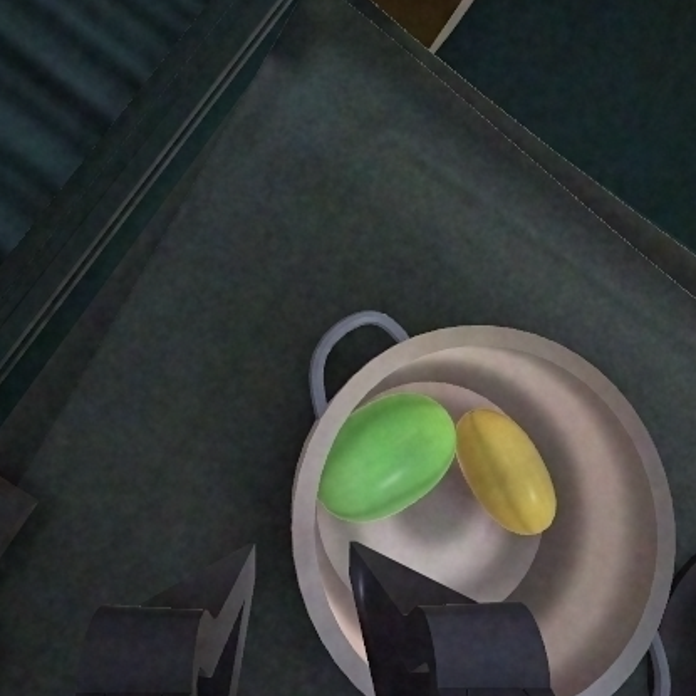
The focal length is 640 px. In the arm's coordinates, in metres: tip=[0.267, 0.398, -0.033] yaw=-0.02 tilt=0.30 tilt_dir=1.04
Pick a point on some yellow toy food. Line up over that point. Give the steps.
Yellow toy food: at (495, 473)
Where the gripper would land: (272, 523)
Error right in the picture ≈ 0.074 m
Error up in the picture ≈ 0.020 m
Picture right, in the arm's axes = (cos(yaw), sin(yaw)) = (cos(-0.02), sin(-0.02)) = (1.000, -0.020)
Picture up, in the arm's axes = (-sin(yaw), cos(yaw)) = (0.020, 1.000)
Move = error right × picture right + error up × picture up = 0.074 × (1.000, -0.020) + 0.020 × (0.020, 1.000) = (0.074, 0.019) m
New position = tip + move = (0.267, 0.398) + (0.074, 0.019) = (0.341, 0.417) m
Length of the move = √(0.074² + 0.019²) = 0.076 m
Lined up before the move (within 0.02 m)? 0.076 ≥ 0.02, so no
